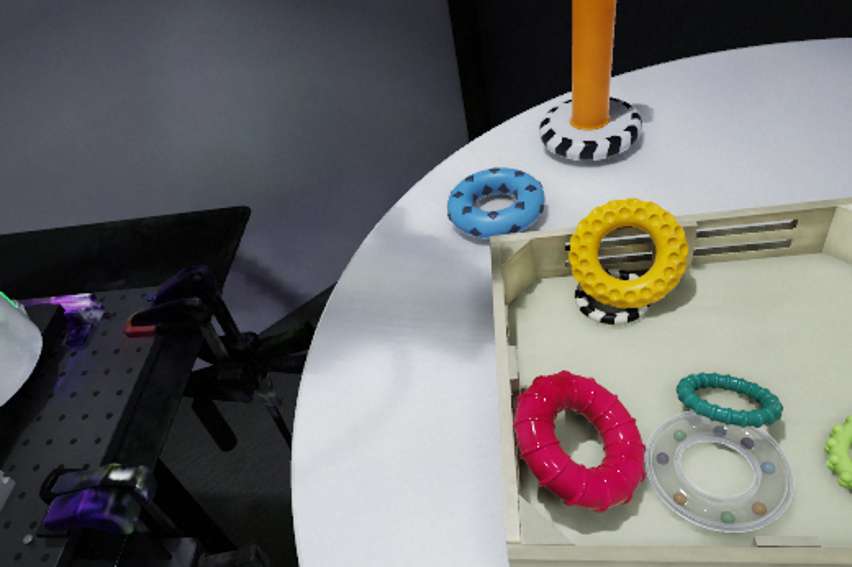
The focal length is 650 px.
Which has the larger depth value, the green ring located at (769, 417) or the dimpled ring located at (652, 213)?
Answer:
The dimpled ring.
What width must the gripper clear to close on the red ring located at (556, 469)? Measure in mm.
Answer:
91 mm.
